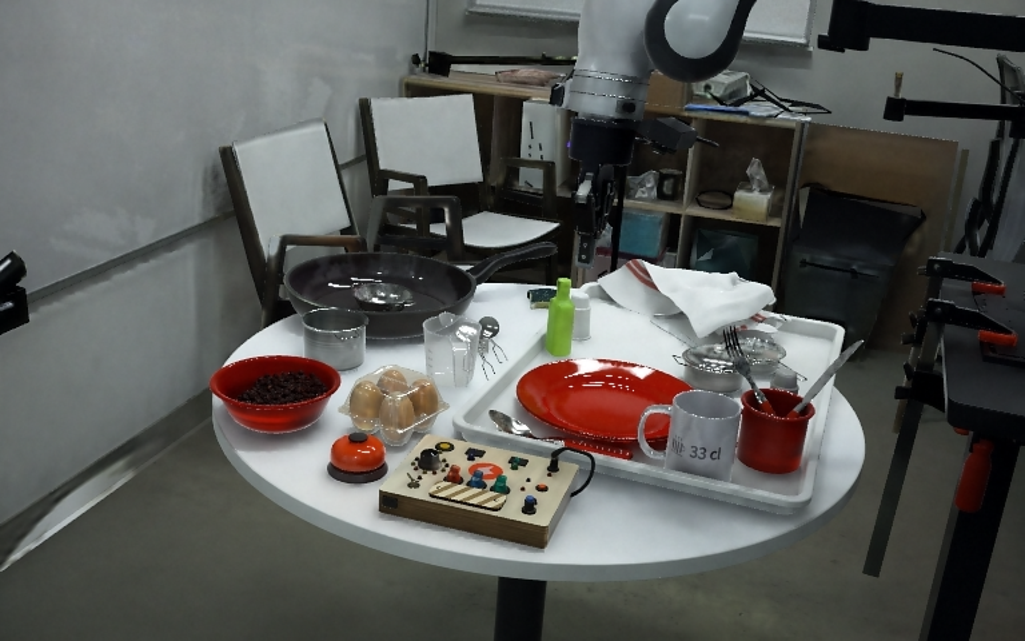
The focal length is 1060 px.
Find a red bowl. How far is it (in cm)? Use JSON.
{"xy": [292, 414], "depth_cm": 130.7}
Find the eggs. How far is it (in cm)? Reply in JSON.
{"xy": [407, 401], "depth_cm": 130.7}
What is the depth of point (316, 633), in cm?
212.1
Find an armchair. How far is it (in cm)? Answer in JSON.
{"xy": [418, 176], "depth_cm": 317.1}
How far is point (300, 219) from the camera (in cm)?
292.6
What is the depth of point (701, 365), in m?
1.529
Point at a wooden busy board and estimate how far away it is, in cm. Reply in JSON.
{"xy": [459, 484], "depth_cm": 119.3}
